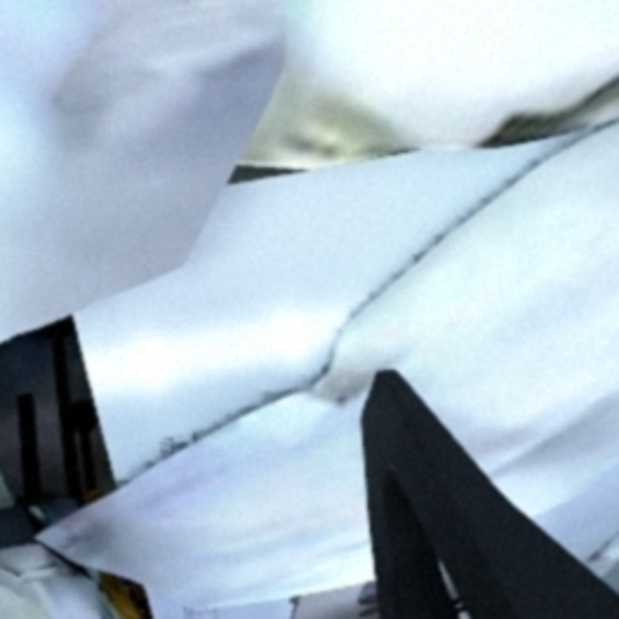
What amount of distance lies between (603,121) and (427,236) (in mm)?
77

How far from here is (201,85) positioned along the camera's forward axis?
16.6 centimetres

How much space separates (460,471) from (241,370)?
206 millimetres

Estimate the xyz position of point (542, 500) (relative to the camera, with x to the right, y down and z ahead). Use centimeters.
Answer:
(17.5, 14.4, 53.9)

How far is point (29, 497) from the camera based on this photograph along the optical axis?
1326 millimetres

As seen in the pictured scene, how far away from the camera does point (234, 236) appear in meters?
0.24

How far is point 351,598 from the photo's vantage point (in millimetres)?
587

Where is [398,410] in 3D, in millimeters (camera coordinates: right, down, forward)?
(13, 15, 110)

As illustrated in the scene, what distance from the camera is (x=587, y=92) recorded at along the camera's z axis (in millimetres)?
236

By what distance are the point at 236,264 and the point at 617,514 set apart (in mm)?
585

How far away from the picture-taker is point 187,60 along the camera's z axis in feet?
0.53

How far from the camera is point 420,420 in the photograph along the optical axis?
108mm

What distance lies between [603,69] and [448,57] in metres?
0.07

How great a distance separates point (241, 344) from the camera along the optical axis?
28.6cm

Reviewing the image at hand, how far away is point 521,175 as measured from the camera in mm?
267

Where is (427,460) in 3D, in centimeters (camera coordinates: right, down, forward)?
(1.6, 2.0, 10.0)

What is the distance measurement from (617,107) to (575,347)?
5.90 inches
